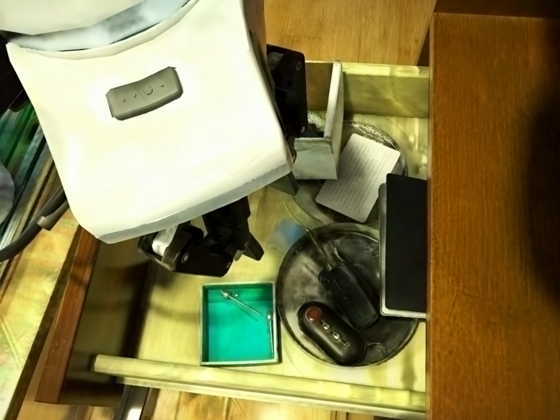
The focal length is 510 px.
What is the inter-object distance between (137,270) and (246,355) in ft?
0.41

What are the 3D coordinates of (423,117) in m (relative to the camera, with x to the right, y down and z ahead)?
(0.150, -0.097, 0.530)

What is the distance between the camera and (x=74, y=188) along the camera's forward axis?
0.14m

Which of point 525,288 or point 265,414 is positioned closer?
point 525,288

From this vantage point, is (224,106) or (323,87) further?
(323,87)

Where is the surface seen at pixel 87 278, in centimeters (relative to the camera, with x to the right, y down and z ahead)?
(-14.1, 5.0, 37.1)

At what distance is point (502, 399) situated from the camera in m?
0.31

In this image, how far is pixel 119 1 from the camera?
0.13m

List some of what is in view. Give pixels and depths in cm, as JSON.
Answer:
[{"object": "white card", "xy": [364, 182], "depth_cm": 49.9}, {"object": "car key fob", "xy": [346, 341], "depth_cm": 43.2}, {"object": "black flip key", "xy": [351, 299], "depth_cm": 44.1}]

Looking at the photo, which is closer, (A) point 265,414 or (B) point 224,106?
(B) point 224,106

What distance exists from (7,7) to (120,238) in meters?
0.07

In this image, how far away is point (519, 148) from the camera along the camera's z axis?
14.86 inches

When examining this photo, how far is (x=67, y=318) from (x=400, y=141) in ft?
1.16

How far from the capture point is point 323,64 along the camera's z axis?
45.9 cm

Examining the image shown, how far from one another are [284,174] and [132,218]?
0.04 meters

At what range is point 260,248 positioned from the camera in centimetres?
33.3

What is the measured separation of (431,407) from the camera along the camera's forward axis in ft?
1.03

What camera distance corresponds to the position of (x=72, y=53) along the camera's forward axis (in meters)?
0.14
